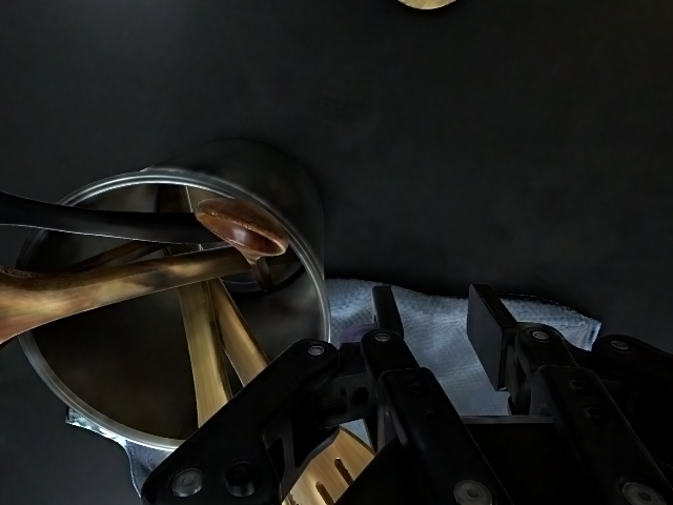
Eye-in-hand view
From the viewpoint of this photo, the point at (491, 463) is 0.082 metres away.
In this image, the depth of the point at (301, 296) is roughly 0.323 metres.
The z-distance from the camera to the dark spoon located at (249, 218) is 0.148 metres.
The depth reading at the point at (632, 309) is 0.383 metres.
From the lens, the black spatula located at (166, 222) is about 0.210 metres away.
